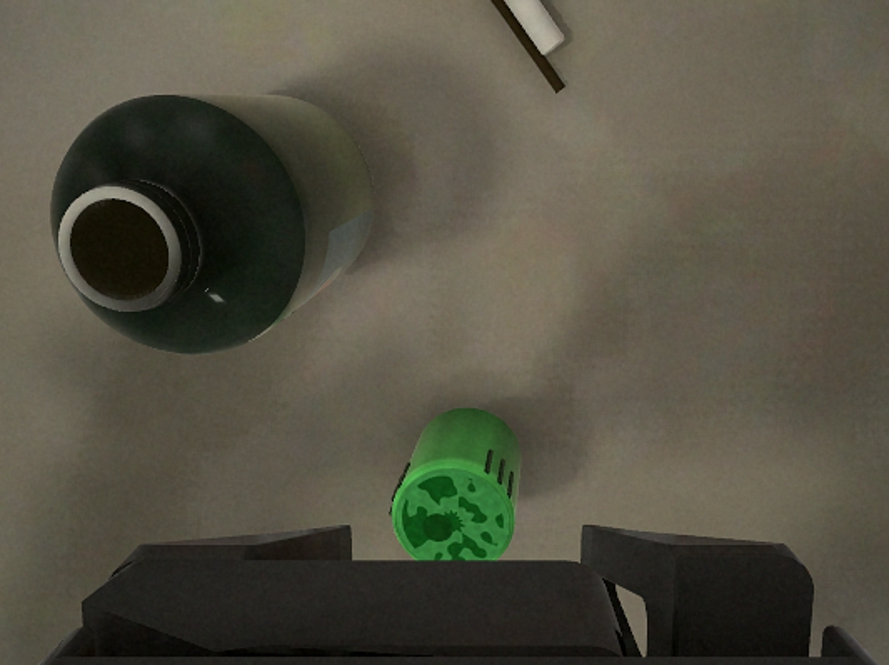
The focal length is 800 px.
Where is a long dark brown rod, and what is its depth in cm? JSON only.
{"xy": [551, 74], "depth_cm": 23.6}
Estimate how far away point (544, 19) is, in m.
0.228
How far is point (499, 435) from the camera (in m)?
0.259
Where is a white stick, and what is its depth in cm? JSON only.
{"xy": [534, 27], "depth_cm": 22.9}
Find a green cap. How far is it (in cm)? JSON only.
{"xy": [461, 449], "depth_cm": 23.9}
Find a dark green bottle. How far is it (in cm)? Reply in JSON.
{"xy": [226, 257], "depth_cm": 17.3}
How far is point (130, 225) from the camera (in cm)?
21.4
